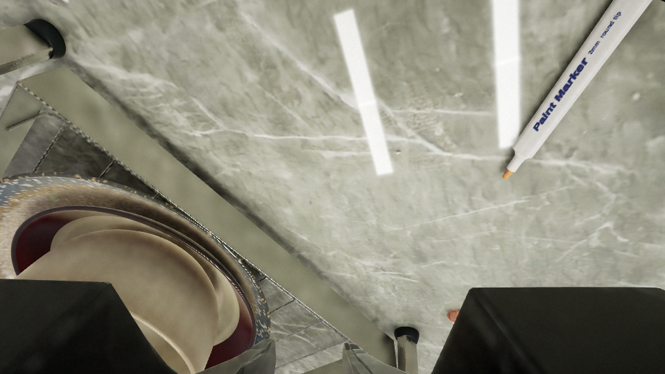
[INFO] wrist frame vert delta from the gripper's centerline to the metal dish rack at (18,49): Up 0.107 m.
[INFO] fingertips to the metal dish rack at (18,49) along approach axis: 0.104 m.
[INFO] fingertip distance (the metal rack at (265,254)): 0.125 m.
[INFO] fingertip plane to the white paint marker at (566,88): 0.075 m.
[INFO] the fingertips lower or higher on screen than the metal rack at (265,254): Lower.
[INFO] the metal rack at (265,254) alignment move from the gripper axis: Left 0.035 m, down 0.042 m.
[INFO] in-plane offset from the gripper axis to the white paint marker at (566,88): Right 0.134 m, up 0.088 m.
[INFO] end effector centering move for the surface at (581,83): Right 0.138 m, up 0.091 m.
